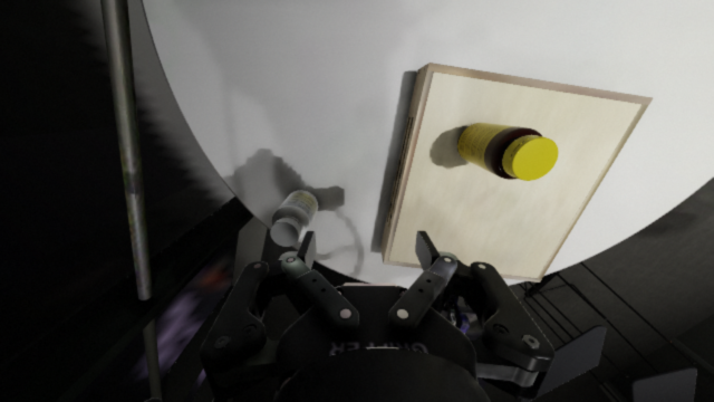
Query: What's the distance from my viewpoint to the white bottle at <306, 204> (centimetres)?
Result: 33.9
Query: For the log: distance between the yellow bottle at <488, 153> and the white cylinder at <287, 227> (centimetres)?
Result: 25.5
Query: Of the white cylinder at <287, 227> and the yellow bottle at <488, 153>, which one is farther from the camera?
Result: white cylinder
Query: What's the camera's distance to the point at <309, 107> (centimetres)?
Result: 32.8
